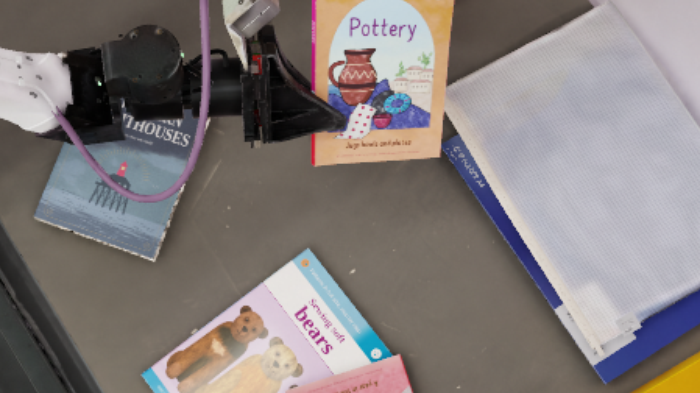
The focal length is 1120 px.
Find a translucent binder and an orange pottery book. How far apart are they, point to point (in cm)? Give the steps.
Translucent binder: at (608, 186), depth ~ 123.1 cm
Orange pottery book: at (387, 72), depth ~ 108.7 cm
Offset across the image ~ 27.8 cm
Depth offset = 123.1 - 108.7 = 14.4 cm
Total distance = sqrt(offset across the image**2 + depth offset**2) = sqrt(27.8**2 + 14.4**2) = 31.3 cm
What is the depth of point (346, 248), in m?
1.249
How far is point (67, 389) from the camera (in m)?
1.240
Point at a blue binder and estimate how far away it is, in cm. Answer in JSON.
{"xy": [629, 353], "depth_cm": 118.9}
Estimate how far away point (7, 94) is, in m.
0.974
